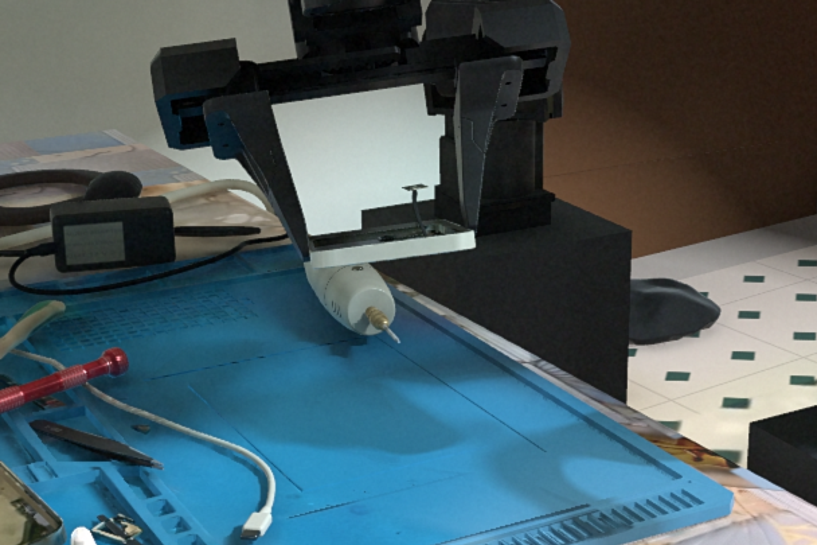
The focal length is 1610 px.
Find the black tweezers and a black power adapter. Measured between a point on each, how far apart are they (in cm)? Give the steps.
Black tweezers: at (122, 450), depth ≈ 73.9 cm
Black power adapter: at (102, 244), depth ≈ 101.6 cm
Gap in the image plane ≈ 13.0 cm
Depth gap = 101.6 − 73.9 = 27.7 cm
Distance = √(gap in the image plane² + depth gap²) = √(13.0² + 27.7²) = 30.6 cm
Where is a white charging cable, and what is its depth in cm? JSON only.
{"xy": [261, 524], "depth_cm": 67.4}
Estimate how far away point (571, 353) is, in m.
1.121
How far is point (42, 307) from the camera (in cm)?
90.1
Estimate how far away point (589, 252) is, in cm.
110.4
